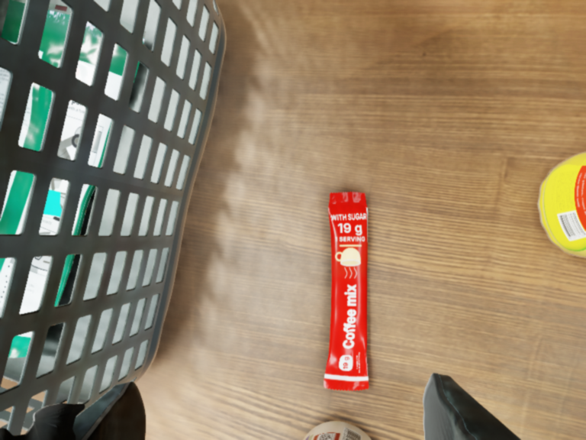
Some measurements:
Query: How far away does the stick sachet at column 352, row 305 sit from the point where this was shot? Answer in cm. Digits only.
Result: 34.7
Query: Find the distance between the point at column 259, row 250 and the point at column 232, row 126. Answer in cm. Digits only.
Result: 11.2
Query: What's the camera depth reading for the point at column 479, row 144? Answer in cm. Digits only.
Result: 34.2
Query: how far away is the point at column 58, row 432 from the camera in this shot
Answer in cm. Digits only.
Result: 6.1
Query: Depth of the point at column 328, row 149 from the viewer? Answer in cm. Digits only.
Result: 36.8
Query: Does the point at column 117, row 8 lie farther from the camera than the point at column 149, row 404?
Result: no
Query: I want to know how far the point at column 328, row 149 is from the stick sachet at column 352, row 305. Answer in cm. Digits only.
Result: 12.8
